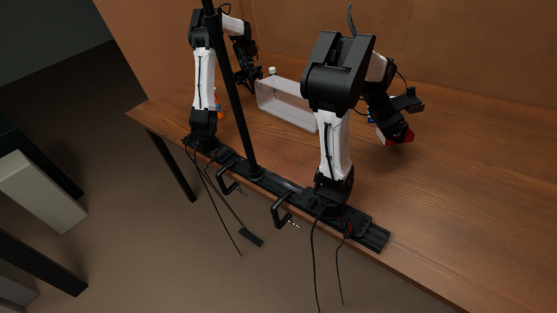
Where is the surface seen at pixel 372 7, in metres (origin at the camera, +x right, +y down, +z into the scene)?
(0.377, -0.598, 1.082)

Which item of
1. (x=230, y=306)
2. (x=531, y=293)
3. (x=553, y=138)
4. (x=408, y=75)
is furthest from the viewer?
(x=230, y=306)

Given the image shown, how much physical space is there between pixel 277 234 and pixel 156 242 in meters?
0.73

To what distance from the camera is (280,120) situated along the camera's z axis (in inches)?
42.42

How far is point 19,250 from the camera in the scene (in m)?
1.15

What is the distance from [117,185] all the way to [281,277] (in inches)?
56.64

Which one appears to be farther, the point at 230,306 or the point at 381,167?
the point at 230,306

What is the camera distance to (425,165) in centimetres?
81.5

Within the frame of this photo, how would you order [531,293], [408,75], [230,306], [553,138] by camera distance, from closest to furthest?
[531,293], [553,138], [408,75], [230,306]

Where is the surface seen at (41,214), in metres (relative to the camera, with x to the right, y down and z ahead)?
(-1.416, 0.345, 1.612)

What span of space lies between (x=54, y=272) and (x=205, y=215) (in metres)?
0.77

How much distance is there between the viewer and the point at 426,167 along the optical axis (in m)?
0.81

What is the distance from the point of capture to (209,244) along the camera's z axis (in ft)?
5.11

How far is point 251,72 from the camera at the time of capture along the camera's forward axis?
1082 mm

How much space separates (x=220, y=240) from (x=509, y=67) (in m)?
1.52

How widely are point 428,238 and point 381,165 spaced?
0.836 ft

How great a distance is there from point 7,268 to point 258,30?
1845mm

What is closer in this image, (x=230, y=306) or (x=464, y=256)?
(x=464, y=256)

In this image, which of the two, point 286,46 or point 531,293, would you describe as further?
point 286,46

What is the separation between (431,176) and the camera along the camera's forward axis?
0.78 meters

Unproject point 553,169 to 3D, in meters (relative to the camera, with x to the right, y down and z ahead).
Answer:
(0.760, 0.035, 0.745)

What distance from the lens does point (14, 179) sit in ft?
4.77

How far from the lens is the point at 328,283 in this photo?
1316mm
